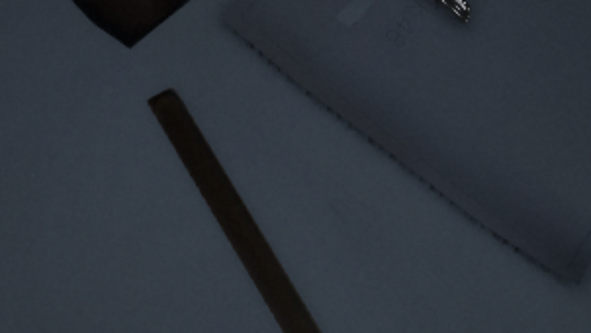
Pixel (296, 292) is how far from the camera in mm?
about 515 millimeters
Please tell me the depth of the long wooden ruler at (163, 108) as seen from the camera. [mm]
about 532 millimeters
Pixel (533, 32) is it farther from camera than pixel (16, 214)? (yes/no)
yes
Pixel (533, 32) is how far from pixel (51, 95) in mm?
about 385 millimeters
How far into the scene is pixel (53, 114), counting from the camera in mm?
about 523 millimeters
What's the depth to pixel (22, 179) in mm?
about 511 millimeters
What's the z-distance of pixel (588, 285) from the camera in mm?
about 544 millimeters
